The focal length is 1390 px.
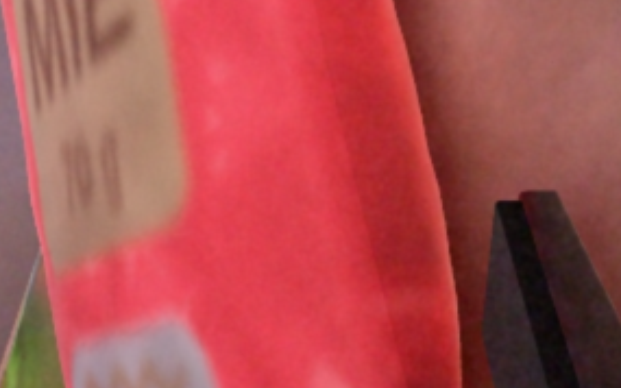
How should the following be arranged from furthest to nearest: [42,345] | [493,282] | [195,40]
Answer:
1. [42,345]
2. [195,40]
3. [493,282]

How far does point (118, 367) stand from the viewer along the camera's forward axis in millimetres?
213

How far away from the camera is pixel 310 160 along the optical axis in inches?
6.98

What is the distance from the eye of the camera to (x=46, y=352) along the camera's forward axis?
0.969 ft

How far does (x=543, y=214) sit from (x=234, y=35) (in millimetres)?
49

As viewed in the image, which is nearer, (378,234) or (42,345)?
(378,234)

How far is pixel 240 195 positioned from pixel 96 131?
0.041 metres

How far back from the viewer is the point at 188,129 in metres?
0.188

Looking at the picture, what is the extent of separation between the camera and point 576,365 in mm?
139

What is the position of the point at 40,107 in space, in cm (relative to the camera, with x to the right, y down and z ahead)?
(-4.7, -1.5, 24.0)

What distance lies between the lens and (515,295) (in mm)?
153

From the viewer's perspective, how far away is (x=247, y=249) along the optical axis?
18.0 centimetres

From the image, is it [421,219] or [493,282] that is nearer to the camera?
[493,282]

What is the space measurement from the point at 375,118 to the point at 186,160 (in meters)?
0.026

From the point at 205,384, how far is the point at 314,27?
0.167 feet

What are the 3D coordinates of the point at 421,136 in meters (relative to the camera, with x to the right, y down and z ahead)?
(0.016, -0.008, 0.203)

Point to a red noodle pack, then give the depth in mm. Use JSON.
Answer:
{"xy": [179, 195], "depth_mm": 190}

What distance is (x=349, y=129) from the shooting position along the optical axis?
181mm
